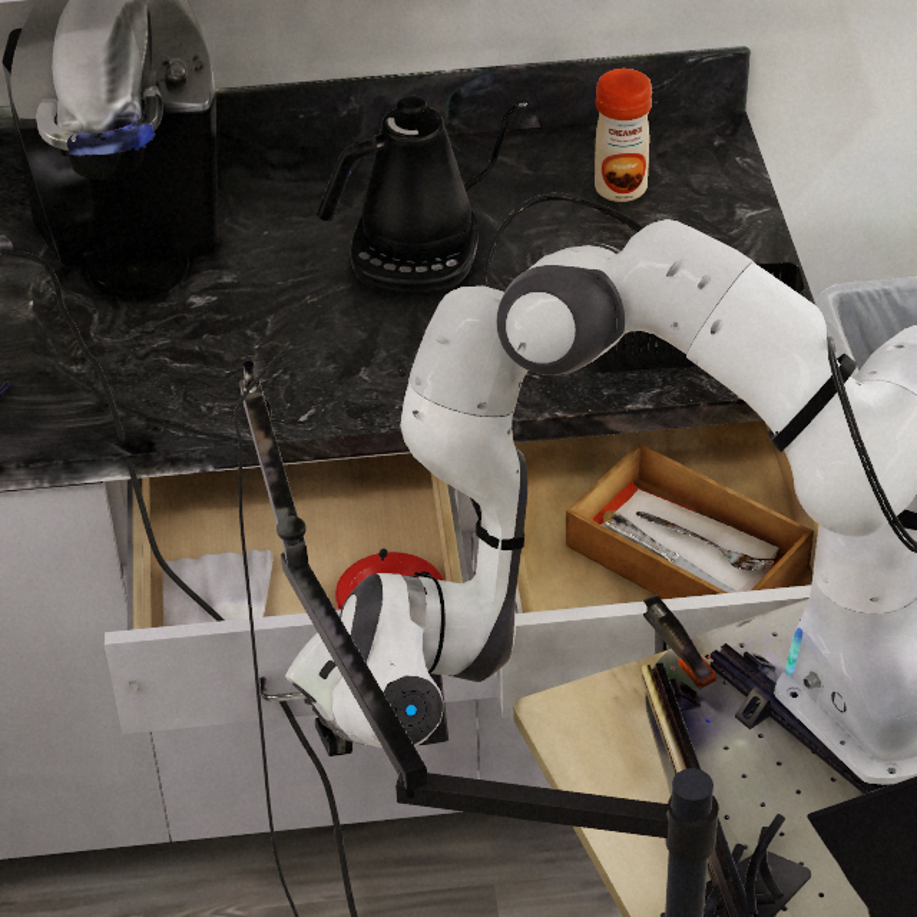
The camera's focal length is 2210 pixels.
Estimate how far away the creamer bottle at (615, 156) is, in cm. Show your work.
True span ≈ 7.2 cm
Endpoints: (594, 156), (649, 156)
Apparent span = 649 − 594 = 55 px
Distance = focal length × true span / apparent span = 2210 × 7.2 / 55 = 289.3 cm
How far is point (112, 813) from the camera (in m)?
3.122
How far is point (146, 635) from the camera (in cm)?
250.7
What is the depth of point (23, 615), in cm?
283.0
